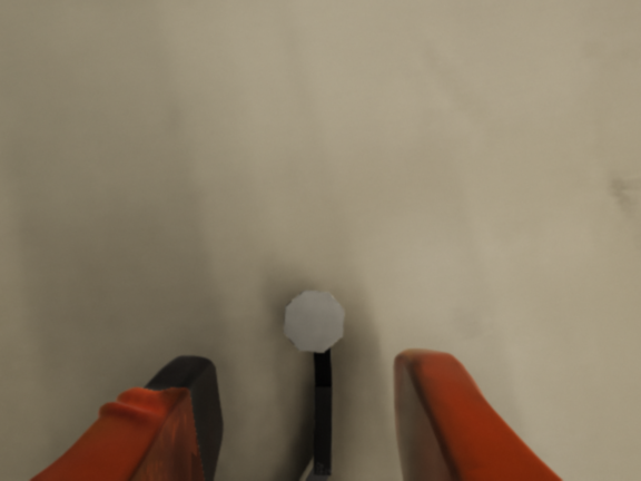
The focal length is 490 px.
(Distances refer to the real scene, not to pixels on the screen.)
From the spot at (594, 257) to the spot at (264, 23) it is 12 cm.
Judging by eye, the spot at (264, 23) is 15 cm from the camera.
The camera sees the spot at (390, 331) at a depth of 14 cm.
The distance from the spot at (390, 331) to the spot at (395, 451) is 3 cm.
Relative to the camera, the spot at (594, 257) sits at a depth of 14 cm.
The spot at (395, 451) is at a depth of 13 cm.
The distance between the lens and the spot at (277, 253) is 14 cm.
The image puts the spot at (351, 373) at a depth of 14 cm.
